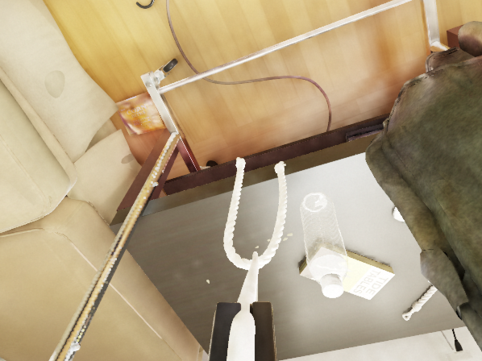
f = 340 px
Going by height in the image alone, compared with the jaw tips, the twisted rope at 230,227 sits higher.
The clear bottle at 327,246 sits 43 cm from the gripper's fingertips.
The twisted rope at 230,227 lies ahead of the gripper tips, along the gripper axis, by 32 cm.
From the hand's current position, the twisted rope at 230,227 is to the left.
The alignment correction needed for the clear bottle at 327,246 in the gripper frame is 11 cm to the right and 24 cm down.
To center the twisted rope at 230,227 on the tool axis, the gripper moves 3 cm to the left and 19 cm down.
